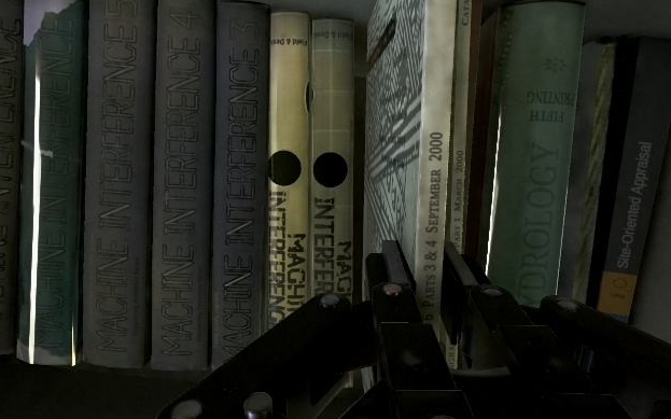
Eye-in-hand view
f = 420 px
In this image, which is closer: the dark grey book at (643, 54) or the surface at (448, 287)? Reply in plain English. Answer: In the depth comparison of the dark grey book at (643, 54) and the surface at (448, 287), the closer one is the surface at (448, 287).
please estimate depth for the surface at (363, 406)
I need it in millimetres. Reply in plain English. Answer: The distance between the lens and the surface at (363, 406) is 82 millimetres.
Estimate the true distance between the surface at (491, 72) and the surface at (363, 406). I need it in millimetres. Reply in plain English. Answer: The distance of the surface at (491, 72) from the surface at (363, 406) is about 201 millimetres.
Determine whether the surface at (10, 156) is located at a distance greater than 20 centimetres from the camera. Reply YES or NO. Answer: YES
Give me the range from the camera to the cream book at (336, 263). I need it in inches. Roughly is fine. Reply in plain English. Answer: Relative to the camera, the cream book at (336, 263) sits at a depth of 11 inches.
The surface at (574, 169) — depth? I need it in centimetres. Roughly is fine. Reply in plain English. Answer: The surface at (574, 169) appears at a camera distance of 27 centimetres.
